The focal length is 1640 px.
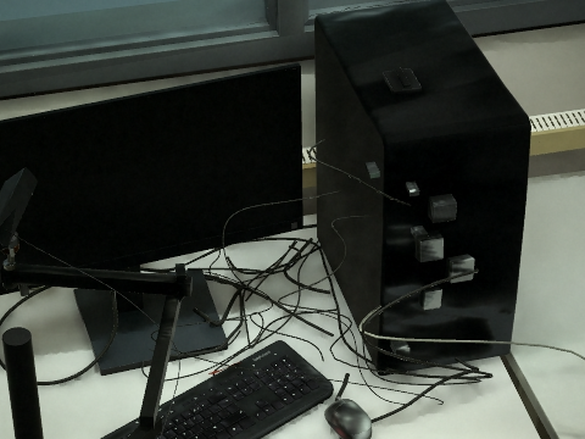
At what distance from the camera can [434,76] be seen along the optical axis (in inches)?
109.21

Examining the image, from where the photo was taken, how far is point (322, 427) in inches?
109.81

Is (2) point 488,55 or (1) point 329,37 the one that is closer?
(1) point 329,37

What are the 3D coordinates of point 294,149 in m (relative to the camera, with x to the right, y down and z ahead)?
(0.003, -0.121, 2.842)

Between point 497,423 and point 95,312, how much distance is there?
2.509 feet

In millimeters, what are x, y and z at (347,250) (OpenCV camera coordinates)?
(100, 56, 2973)

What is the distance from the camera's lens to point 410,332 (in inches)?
111.88

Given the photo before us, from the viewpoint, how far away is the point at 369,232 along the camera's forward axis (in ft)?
9.163

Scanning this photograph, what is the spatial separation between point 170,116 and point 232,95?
0.110 m

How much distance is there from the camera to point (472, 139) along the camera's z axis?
2643 mm

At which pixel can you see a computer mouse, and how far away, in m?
(343, 418), 2.754 m

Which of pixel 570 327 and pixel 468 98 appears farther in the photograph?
pixel 570 327

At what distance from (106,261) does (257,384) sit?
336mm

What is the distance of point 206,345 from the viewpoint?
115.77 inches

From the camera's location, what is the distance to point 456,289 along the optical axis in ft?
9.215

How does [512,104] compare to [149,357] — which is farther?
[149,357]

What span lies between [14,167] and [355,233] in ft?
2.030

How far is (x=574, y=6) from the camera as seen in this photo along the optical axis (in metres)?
3.165
